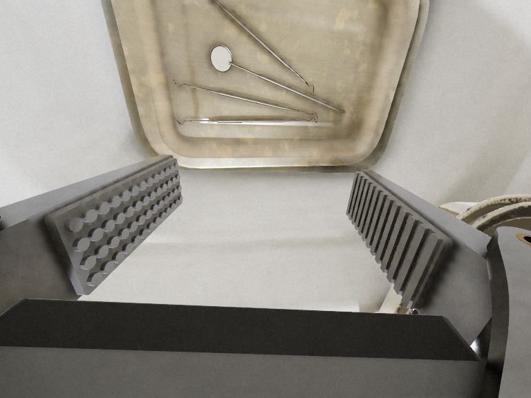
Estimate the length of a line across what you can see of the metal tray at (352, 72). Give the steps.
Real size ≈ 25.9 cm
Opposite edges: (132, 84), (397, 84)
Apparent size = 397 − 132 = 265 px
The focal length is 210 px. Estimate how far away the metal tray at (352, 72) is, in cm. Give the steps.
Depth = focal length × real size / apparent size = 210 × 25.9 / 265 = 20.5 cm
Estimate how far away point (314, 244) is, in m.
0.235
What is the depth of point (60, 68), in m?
0.176
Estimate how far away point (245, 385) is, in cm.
1.8
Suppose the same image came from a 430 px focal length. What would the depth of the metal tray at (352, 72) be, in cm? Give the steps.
Depth = focal length × real size / apparent size = 430 × 25.9 / 265 = 42.0 cm
